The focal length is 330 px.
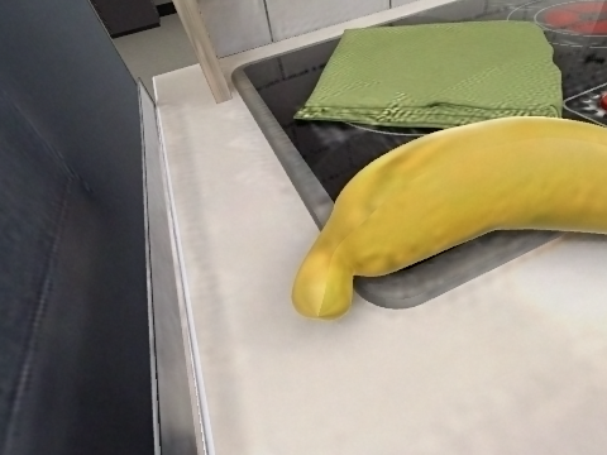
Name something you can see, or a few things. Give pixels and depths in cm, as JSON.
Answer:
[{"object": "yellow banana", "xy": [430, 172], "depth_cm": 6.9}, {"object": "green cloth", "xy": [381, 92], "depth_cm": 14.3}]

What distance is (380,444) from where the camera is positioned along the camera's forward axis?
6.5 centimetres

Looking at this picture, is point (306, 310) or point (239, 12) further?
point (239, 12)

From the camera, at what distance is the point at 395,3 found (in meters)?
0.256

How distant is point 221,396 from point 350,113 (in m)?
0.114

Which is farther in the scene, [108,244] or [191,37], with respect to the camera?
[108,244]

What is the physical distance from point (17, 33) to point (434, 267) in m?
0.438

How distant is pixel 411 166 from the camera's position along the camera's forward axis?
0.231 feet

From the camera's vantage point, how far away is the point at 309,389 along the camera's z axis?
7.5 cm

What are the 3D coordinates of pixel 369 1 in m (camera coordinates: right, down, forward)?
(0.052, -0.174, 0.250)

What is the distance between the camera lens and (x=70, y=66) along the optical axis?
1.427ft

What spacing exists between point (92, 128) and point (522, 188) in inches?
18.56

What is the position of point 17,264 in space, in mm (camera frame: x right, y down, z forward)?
(-167, 22, 214)

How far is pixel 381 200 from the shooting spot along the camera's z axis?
70 mm

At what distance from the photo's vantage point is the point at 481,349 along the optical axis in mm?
72

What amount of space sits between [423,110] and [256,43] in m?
0.167

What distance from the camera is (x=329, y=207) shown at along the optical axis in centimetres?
10.8

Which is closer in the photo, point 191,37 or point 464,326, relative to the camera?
point 464,326
